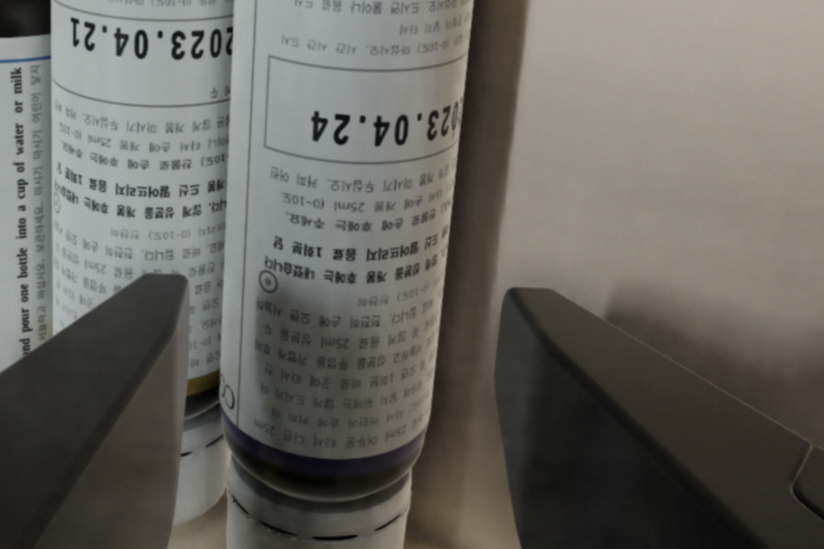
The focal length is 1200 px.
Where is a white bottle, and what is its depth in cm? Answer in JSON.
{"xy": [343, 346], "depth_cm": 12.0}
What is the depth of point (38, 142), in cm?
14.0
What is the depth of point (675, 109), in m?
0.119
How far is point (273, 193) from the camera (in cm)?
11.7
